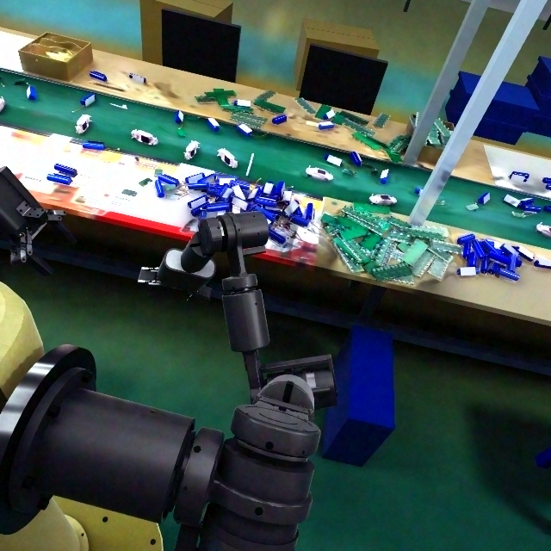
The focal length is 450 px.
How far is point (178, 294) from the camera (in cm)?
204.6
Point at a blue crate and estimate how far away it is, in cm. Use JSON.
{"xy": [365, 360], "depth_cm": 156.2}
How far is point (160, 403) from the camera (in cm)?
169.1
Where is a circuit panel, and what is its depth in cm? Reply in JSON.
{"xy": [358, 267], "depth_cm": 127.7}
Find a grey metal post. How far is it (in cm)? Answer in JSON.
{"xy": [510, 45], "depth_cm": 104.7}
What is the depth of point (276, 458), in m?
0.39
